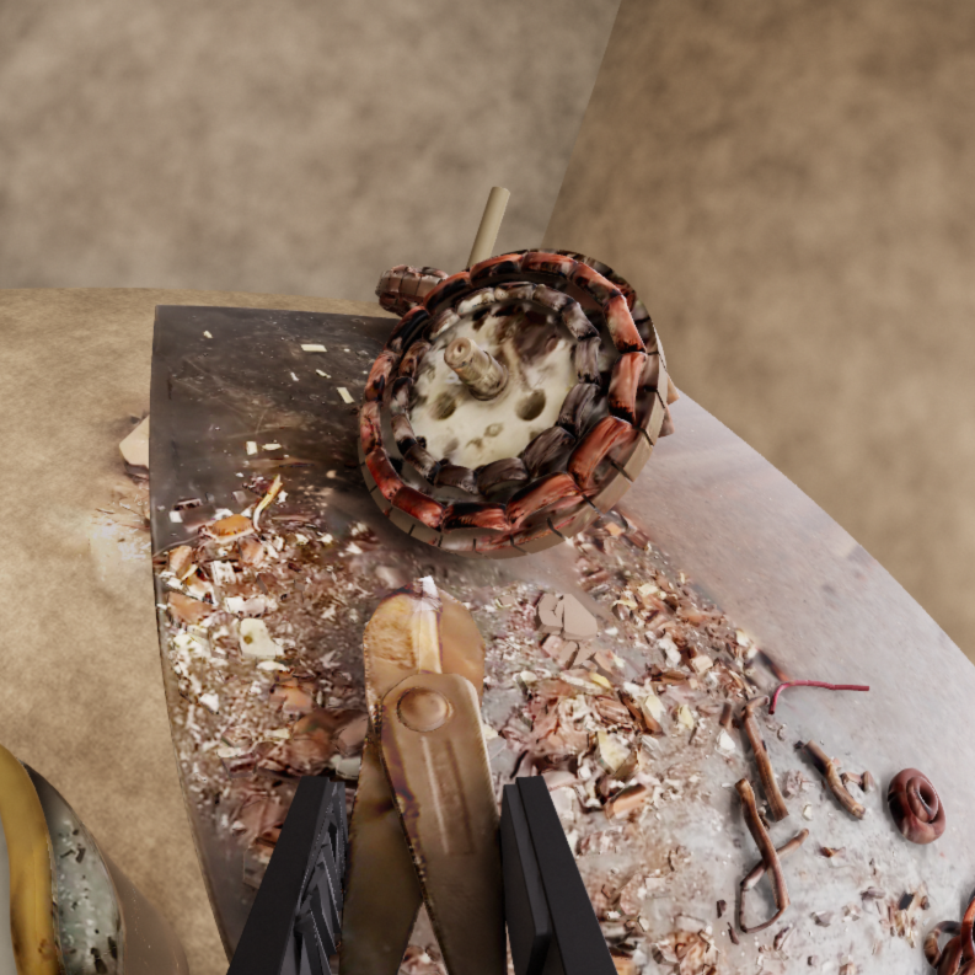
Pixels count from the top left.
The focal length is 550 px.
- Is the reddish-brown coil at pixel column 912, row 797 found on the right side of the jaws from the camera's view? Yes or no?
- yes
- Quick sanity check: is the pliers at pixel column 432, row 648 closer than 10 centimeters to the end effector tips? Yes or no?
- yes
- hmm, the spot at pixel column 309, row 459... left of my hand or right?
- left
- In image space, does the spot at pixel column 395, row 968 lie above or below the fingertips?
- below
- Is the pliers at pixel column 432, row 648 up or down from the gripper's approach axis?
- up
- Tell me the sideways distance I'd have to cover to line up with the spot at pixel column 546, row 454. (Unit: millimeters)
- right 48 millimeters
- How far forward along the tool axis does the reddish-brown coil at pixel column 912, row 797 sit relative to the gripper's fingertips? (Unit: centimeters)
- roughly 3.9 centimeters
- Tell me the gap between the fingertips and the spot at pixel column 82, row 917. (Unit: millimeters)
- roughly 397 millimeters
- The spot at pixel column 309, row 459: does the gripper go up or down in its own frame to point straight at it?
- up
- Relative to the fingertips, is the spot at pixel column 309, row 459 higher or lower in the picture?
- higher
